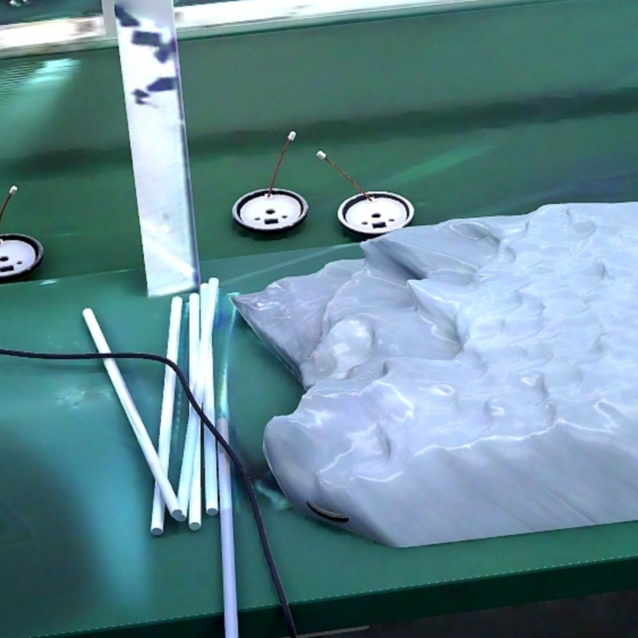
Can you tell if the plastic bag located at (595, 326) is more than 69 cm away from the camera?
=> Yes.
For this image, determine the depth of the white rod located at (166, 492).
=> 121 cm.
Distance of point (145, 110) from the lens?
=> 133 cm.
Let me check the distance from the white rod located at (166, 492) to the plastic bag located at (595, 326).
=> 34 cm.
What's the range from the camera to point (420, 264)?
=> 135 cm.
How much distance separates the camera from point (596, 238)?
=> 137 cm.
